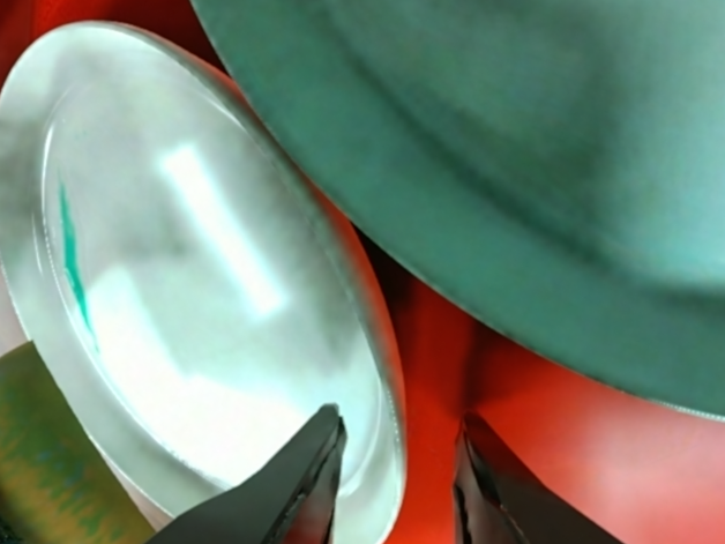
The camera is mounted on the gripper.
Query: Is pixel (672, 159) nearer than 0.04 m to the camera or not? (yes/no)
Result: no
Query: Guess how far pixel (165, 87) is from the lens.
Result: It's 0.101 m away.
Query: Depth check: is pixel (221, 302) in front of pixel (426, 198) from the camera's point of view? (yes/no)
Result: no
